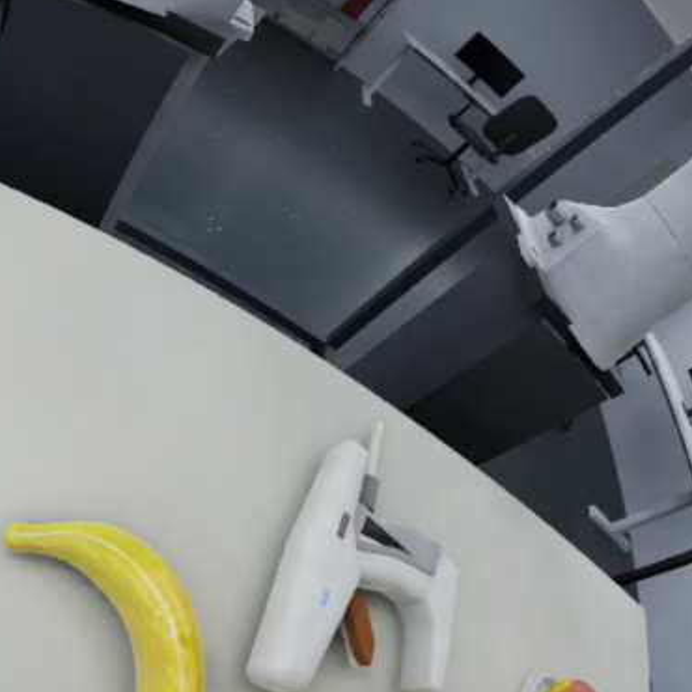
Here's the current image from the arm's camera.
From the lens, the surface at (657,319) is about 46.3 cm away.
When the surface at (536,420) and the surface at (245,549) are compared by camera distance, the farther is the surface at (536,420).
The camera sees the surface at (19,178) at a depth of 37.5 cm.
